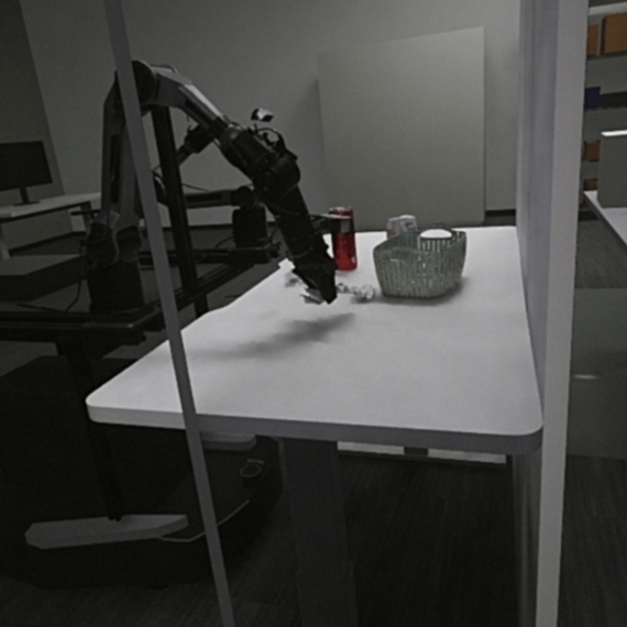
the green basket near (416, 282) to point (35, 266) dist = 1.00 meters
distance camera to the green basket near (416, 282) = 1.06 meters
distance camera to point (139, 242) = 1.04 meters
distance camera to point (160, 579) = 1.36 meters
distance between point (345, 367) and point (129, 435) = 0.81 meters
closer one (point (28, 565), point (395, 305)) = point (395, 305)
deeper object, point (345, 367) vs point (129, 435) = point (129, 435)
